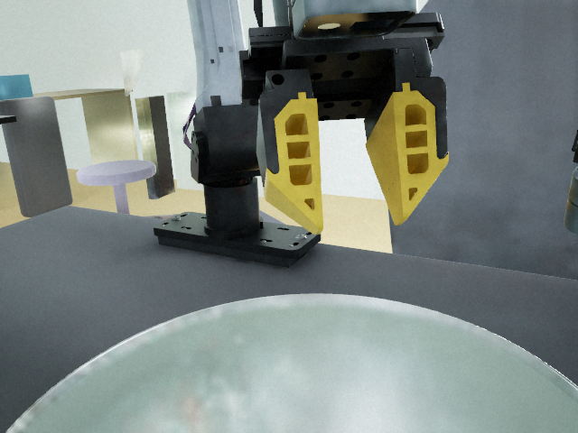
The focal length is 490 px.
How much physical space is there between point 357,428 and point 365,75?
0.592 ft

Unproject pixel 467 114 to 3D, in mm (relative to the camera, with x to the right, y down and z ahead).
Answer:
(299, -172, 820)

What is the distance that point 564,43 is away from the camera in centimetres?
75.0

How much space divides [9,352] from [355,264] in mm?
325

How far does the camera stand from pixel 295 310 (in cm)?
25.8

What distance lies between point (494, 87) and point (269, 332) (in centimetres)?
69.9

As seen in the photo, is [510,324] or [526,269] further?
[526,269]

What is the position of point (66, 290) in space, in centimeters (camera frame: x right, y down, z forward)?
(-22.2, 7.4, 48.8)

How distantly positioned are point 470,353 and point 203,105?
36.6 cm

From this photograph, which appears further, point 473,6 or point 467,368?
point 473,6

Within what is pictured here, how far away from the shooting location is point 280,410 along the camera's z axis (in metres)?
0.255

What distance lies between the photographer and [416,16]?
0.791ft

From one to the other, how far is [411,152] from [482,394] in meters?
0.115

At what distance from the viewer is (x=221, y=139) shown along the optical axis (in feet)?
1.612

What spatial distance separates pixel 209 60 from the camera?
0.494 metres

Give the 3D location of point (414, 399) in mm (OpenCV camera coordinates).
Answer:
(62, 90, 240)

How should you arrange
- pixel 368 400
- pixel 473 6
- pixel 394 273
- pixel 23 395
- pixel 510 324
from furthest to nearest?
pixel 473 6, pixel 394 273, pixel 510 324, pixel 23 395, pixel 368 400

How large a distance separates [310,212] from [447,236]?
69.5 centimetres

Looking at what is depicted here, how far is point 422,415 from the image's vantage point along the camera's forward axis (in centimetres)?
23.6

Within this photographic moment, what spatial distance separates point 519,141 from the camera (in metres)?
0.796

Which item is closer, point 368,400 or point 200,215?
point 368,400

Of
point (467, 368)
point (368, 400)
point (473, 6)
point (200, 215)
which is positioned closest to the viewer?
point (467, 368)

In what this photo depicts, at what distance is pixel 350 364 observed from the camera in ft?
0.840
